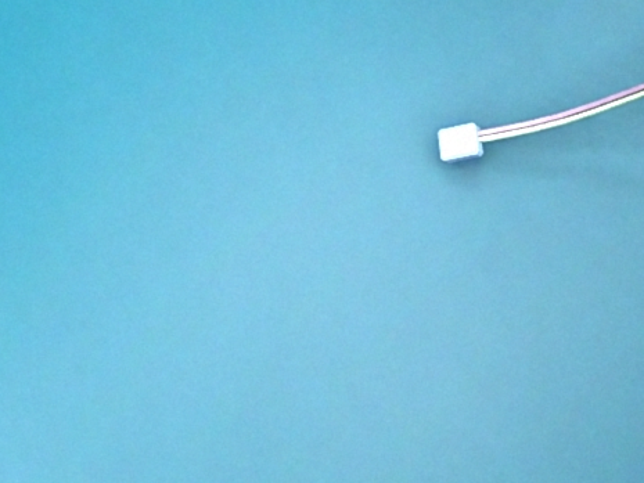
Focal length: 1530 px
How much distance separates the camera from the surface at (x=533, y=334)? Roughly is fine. Maybe 27 cm.
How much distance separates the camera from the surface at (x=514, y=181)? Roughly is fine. Maybe 27 cm.
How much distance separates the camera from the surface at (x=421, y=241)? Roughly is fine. Maybe 27 cm.
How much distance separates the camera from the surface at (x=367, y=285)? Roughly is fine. Maybe 27 cm.
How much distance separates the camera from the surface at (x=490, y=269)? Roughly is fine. Maybe 27 cm.
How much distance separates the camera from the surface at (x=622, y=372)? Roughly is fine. Maybe 26 cm.
